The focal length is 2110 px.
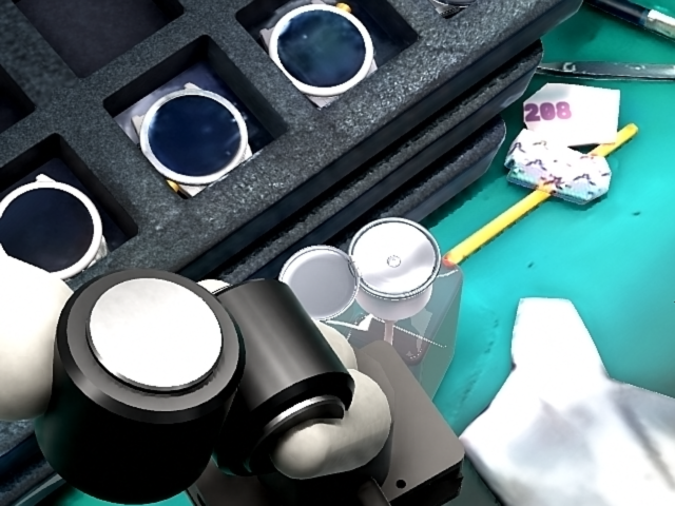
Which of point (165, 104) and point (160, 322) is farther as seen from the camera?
point (165, 104)

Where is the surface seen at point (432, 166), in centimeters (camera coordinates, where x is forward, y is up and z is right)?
(108.2, 4.5, 4.9)

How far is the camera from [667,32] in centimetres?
116.5

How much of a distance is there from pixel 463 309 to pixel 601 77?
0.166 m

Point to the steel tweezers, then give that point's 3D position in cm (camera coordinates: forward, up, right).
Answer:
(622, 67), at (115.8, 10.2, 15.7)

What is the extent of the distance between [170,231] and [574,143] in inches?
10.54

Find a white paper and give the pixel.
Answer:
(570, 108)

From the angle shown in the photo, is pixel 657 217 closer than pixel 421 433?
No

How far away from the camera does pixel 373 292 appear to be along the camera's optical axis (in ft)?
3.128

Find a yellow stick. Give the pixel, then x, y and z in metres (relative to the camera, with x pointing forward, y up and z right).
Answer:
(535,197), at (1.114, 0.029, 0.104)

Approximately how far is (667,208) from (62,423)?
0.500 metres

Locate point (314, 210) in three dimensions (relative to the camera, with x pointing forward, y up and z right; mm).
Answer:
(1021, 21, -11)

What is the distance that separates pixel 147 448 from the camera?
693mm

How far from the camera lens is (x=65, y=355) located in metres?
0.688

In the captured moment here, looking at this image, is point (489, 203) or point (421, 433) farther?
point (489, 203)

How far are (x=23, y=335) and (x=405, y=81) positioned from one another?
363 millimetres

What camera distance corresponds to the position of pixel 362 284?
0.955 meters

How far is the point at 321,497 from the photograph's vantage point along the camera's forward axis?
0.827 m

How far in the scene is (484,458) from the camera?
103.7 centimetres

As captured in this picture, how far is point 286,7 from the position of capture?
105.2cm

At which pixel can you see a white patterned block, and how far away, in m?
(540, 171), 1.114 m
